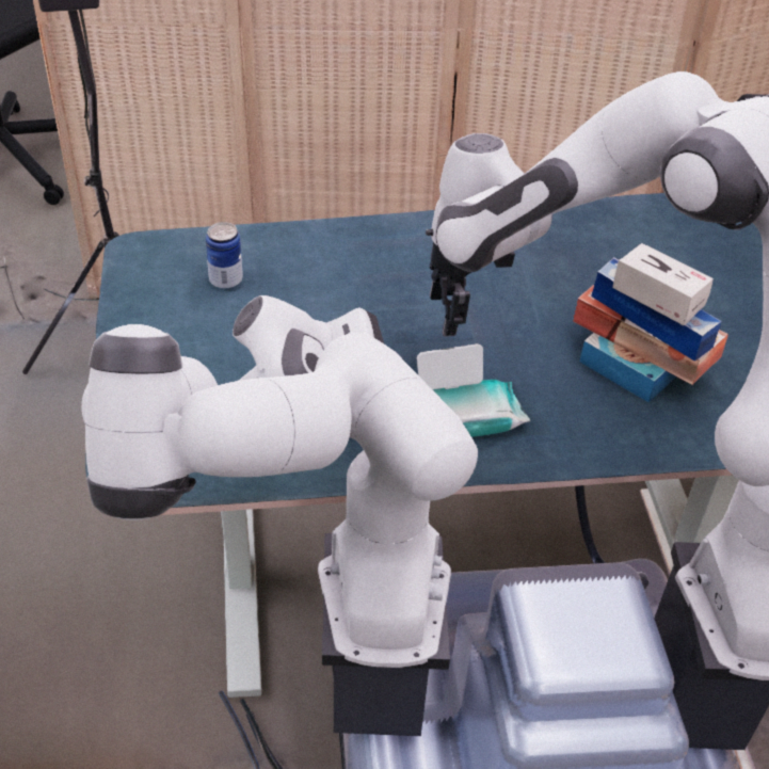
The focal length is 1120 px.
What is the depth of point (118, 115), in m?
2.803
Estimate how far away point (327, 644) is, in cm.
152.6
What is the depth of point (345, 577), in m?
1.519
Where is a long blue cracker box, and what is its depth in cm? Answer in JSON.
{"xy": [688, 342], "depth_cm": 175.3}
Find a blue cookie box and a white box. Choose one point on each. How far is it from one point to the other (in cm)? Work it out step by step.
Blue cookie box: pixel (624, 363), depth ≈ 183.7 cm
White box: pixel (687, 289), depth ≈ 171.8 cm
Difference in the image plane ≈ 12.6 cm
Depth difference = 183.7 - 171.8 = 11.9 cm
Distance = √(difference in the image plane² + depth difference²) = √(12.6² + 11.9²) = 17.3 cm
